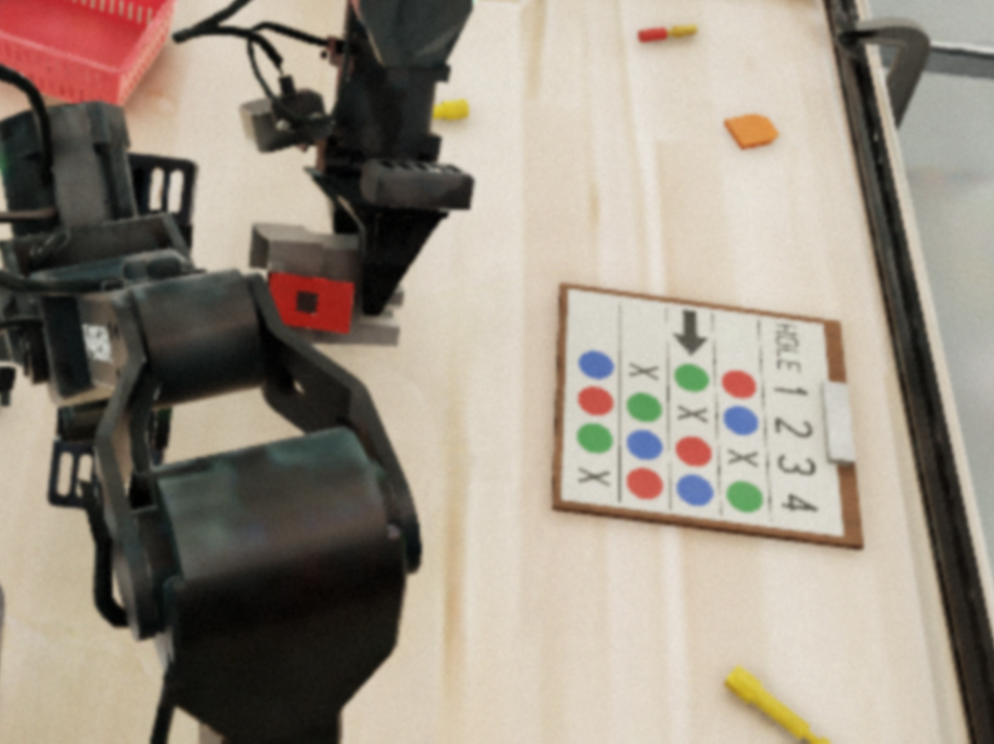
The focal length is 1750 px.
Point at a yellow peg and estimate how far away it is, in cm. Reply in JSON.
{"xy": [752, 687], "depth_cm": 93.6}
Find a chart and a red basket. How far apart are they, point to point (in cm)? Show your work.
Chart: pixel (661, 378), depth ~ 107.9 cm
Red basket: pixel (45, 51), depth ~ 111.9 cm
Difference in the image plane ~ 44.1 cm
Depth difference = 111.9 - 107.9 = 4.0 cm
Straight-line distance = sqrt(difference in the image plane**2 + depth difference**2) = sqrt(44.1**2 + 4.0**2) = 44.3 cm
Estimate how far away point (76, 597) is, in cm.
93.0
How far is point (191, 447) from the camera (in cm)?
100.3
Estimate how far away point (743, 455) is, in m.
1.048
